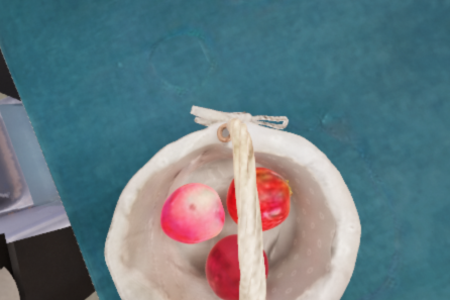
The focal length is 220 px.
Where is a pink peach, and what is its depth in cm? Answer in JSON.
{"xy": [203, 222], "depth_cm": 24.3}
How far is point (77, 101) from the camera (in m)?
0.333
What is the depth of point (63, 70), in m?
0.337
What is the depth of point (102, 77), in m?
0.335
